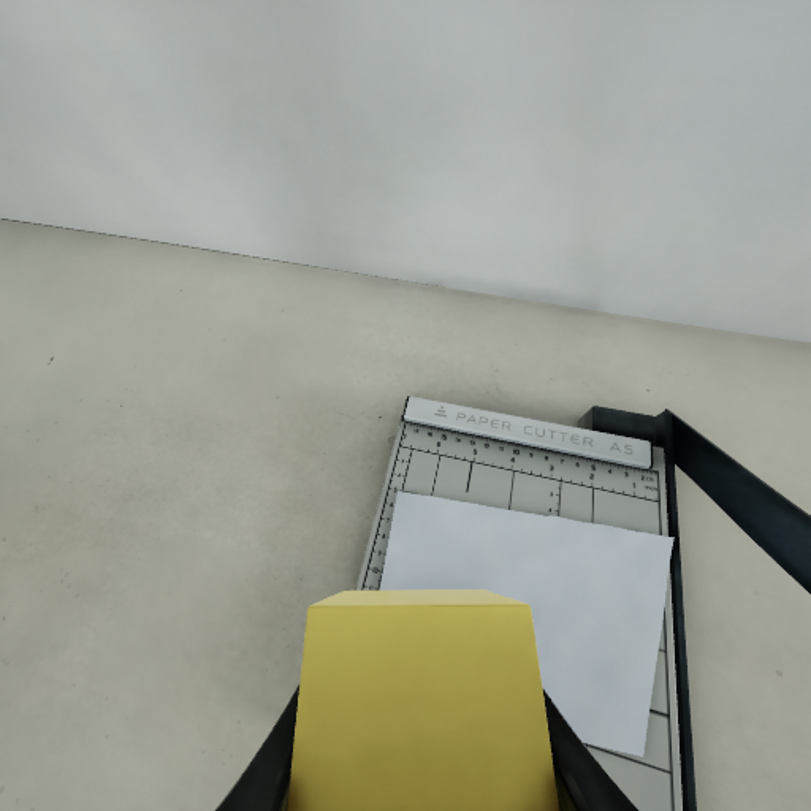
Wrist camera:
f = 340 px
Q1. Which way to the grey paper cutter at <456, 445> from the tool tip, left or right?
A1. In the photo, the grey paper cutter at <456, 445> is found to the right of the gripper.

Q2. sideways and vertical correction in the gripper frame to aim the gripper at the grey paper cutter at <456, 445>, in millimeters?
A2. To center the grey paper cutter at <456, 445> on the tool axis, the gripper moves 32mm right and 44mm up.

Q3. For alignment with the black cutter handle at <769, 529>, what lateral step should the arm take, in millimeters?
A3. Laterally, the black cutter handle at <769, 529> lies away from the gripper tips by 158mm right.

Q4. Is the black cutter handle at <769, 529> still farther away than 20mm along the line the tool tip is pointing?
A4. yep

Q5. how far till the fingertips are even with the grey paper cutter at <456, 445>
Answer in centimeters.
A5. The grey paper cutter at <456, 445> lies ahead of the gripper tips, along the gripper axis, by 13.4cm.

